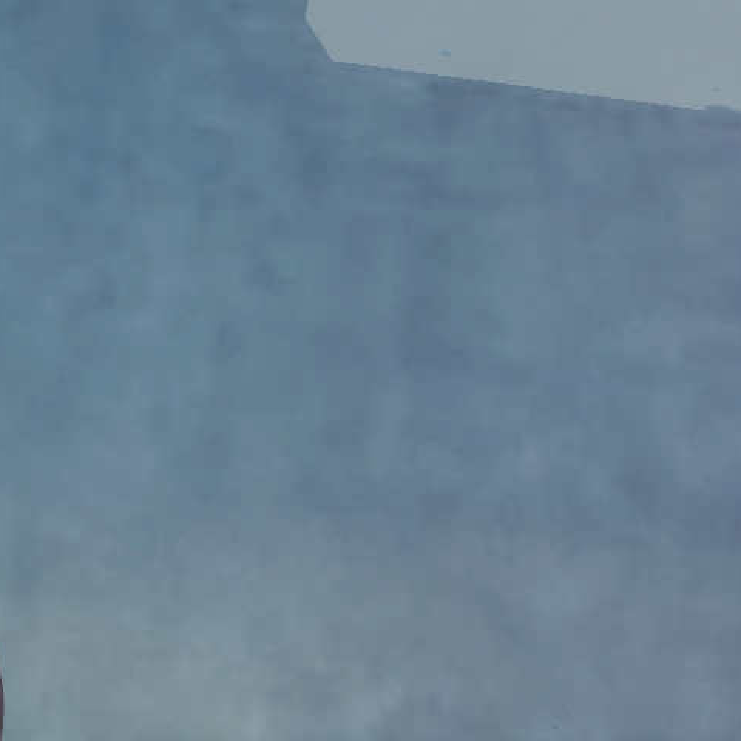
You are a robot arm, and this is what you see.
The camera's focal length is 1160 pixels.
Question: Tell me whether point (625, 161) is left or right of the end effector.
Answer: Right

Question: Lateral offset, tool tip to point (91, 201)? Use cm.
Answer: Left: 6.3 cm

Question: Compute the distance along the gripper's forward axis from the finger tips to point (91, 201). Use cm.
Answer: Roughly 15.6 cm

Question: Tool tip moves 10 cm along its heading. Still short of point (625, 161) afterwards? True or false?
Answer: True

